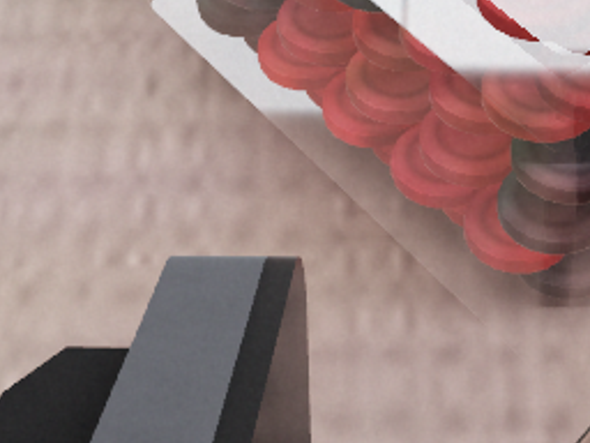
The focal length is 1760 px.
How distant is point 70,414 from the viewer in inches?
3.30

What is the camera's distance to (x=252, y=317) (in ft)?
0.274

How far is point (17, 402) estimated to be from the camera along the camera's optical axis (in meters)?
0.085

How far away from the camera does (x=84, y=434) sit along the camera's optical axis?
8.2 cm

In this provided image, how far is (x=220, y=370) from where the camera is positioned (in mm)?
79

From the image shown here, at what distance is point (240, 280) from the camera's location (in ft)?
0.287

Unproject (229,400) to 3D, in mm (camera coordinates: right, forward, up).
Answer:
(-3, 76, -8)

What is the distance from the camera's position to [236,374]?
78mm

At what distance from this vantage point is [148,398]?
7.6 cm

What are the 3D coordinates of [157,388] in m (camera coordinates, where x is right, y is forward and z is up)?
(-0.006, 0.077, -0.007)
